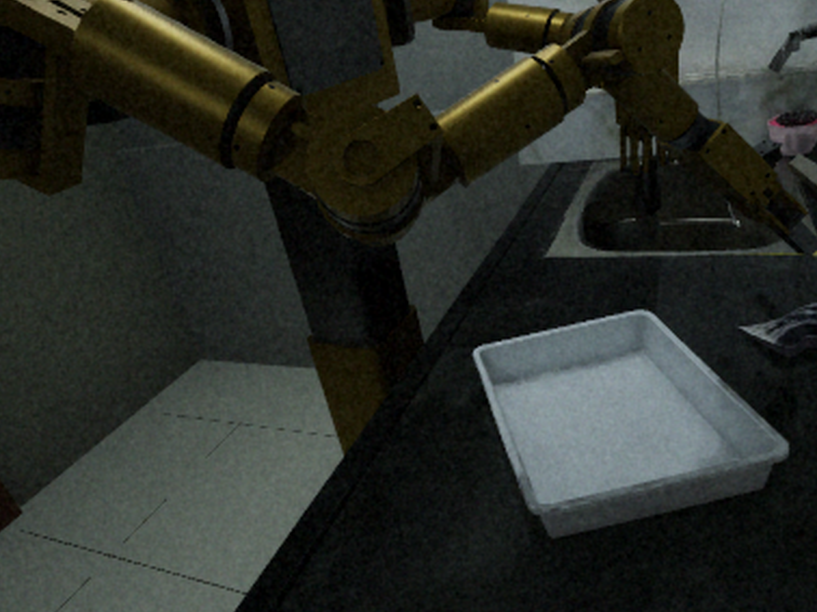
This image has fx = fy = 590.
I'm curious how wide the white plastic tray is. 24.3 centimeters
